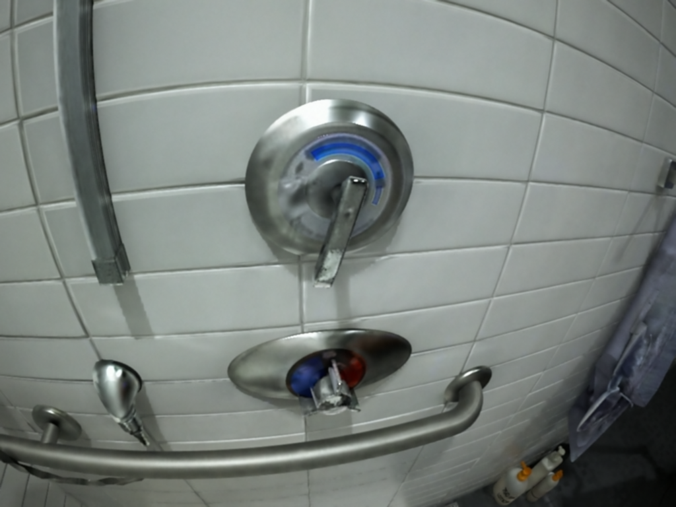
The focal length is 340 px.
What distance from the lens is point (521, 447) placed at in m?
0.825

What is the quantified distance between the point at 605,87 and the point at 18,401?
859 mm

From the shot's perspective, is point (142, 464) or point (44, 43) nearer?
point (44, 43)

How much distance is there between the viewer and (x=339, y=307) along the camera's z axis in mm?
330

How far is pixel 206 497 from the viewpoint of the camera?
0.533 m

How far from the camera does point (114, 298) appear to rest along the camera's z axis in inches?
10.46

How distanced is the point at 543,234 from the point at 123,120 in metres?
0.429

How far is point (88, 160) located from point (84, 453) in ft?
1.221

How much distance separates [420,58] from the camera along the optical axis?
22.2cm

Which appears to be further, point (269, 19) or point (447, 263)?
point (447, 263)

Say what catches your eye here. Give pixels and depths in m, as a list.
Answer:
- lavender towel [631, 380]: 0.494 m
- white bottle [511, 489]: 0.876 m
- cream bottle [551, 459]: 0.853 m

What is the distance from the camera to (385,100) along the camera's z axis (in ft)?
0.770

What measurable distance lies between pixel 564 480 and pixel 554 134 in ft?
4.795

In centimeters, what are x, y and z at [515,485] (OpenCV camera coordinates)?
(61.3, 80.0, 86.7)

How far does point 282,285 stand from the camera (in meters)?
0.301

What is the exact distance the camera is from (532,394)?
59.3cm

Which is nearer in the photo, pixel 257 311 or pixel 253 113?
pixel 253 113

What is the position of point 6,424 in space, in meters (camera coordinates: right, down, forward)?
(-0.558, 0.289, 0.323)
